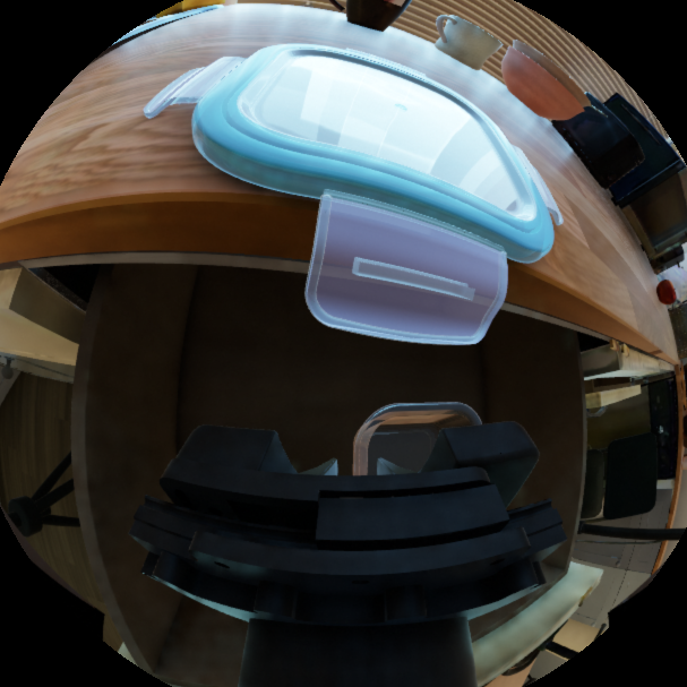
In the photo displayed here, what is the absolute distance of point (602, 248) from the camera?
12.7cm

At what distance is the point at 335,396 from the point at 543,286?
19.2 cm

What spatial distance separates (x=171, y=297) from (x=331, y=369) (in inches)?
5.99

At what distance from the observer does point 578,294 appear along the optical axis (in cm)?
8.3

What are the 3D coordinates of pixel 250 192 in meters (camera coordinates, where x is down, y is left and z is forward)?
(-0.033, 0.020, 0.049)

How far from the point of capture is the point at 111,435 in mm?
90

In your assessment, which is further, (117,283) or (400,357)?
(400,357)

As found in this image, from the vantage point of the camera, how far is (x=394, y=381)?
0.843 feet

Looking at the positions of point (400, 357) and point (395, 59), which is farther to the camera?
point (400, 357)

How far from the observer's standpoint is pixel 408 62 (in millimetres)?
121

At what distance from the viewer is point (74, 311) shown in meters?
0.089

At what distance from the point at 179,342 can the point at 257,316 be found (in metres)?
0.076

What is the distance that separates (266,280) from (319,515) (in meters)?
0.241

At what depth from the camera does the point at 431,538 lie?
2.9cm

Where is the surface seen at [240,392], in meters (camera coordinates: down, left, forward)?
(0.042, 0.089, 0.215)

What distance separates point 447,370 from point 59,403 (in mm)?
1357

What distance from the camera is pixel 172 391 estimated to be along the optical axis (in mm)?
185

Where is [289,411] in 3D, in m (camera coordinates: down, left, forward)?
(0.059, 0.048, 0.222)

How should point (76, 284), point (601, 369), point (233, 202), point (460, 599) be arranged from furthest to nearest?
1. point (601, 369)
2. point (76, 284)
3. point (233, 202)
4. point (460, 599)

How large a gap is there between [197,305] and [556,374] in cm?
34.5

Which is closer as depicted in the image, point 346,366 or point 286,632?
point 286,632

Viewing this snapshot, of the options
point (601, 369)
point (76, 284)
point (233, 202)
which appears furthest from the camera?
point (601, 369)

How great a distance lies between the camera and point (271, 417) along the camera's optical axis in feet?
0.711
